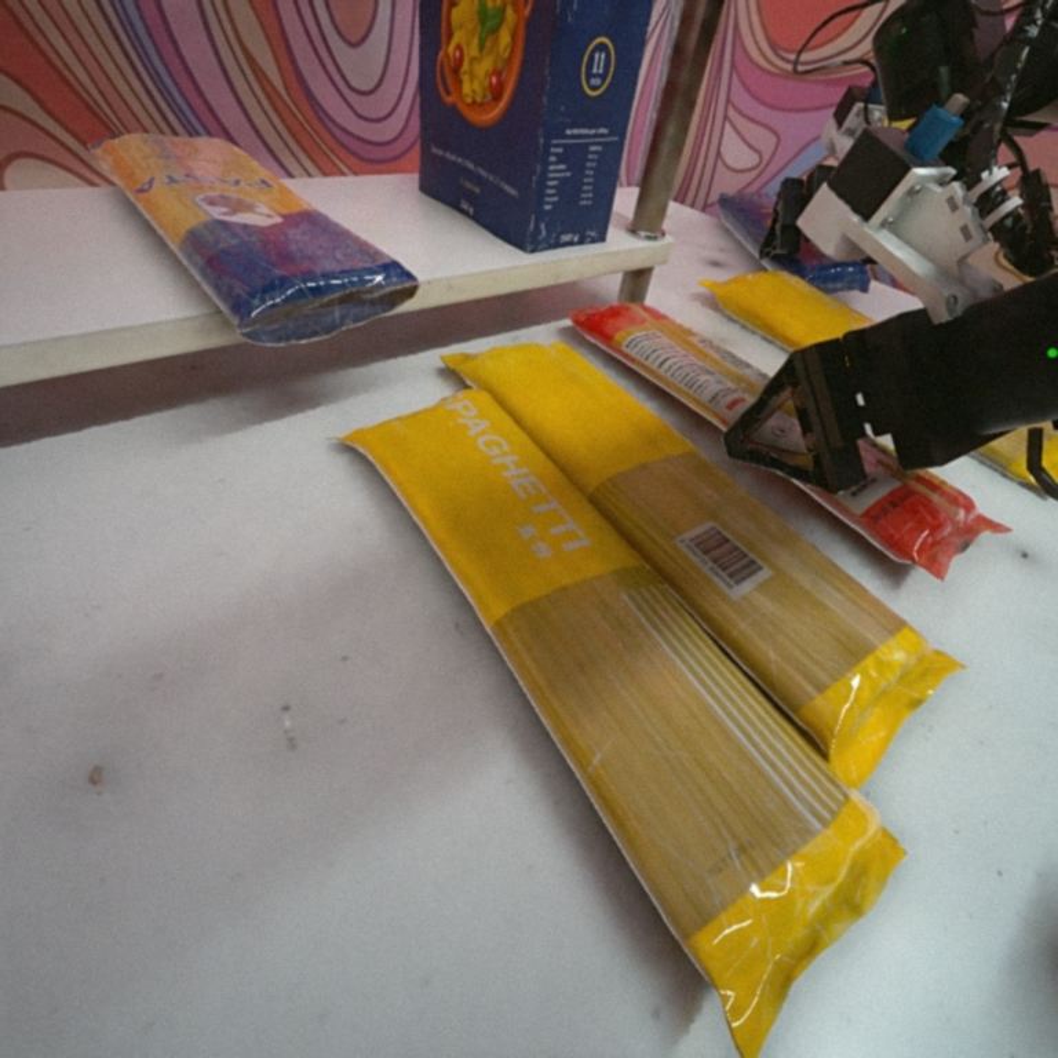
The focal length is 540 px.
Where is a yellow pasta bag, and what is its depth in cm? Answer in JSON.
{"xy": [642, 703], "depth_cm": 17.6}
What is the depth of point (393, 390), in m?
0.337
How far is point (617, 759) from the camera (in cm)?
16.2
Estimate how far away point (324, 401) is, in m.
0.320
